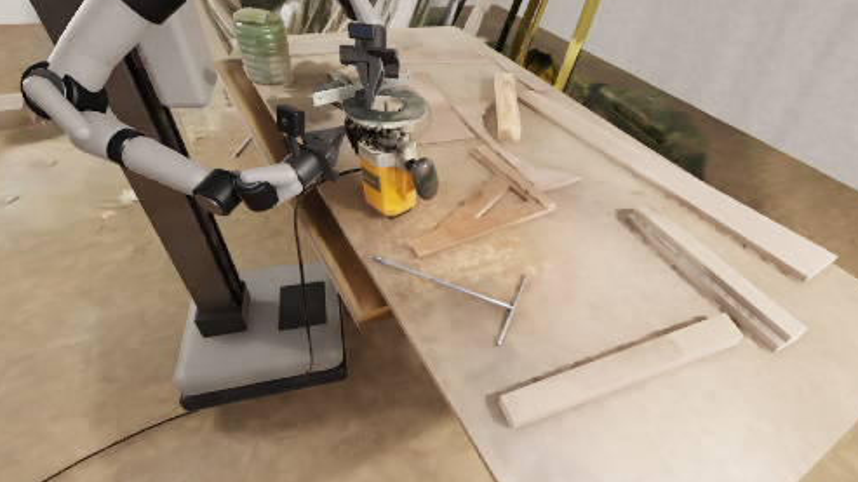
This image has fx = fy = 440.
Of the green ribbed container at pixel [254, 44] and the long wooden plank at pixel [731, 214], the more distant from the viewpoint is the green ribbed container.
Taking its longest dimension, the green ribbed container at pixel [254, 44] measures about 24 centimeters.
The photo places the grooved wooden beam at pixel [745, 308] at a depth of 87 centimeters.
